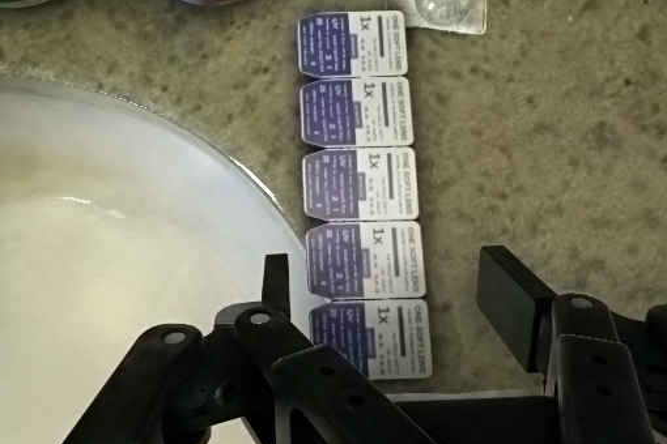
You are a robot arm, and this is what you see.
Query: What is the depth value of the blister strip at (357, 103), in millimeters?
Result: That's 210mm.
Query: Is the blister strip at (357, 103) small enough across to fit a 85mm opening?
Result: Yes
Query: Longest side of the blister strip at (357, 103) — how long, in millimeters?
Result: Maybe 146mm.
